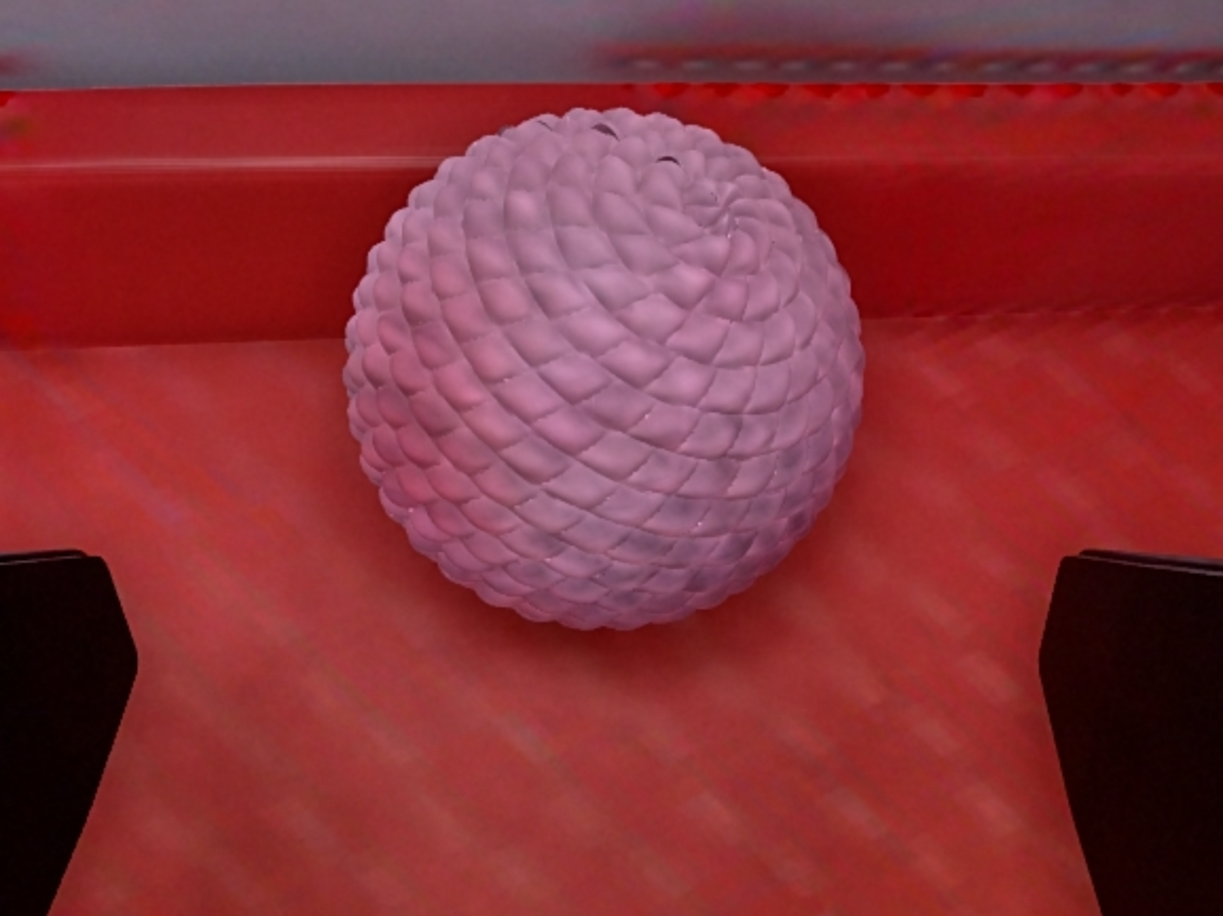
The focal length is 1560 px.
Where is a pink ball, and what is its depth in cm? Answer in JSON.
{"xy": [568, 419], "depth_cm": 10.5}
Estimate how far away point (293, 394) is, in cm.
14.4
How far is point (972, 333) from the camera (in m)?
0.15
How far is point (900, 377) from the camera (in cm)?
14.4
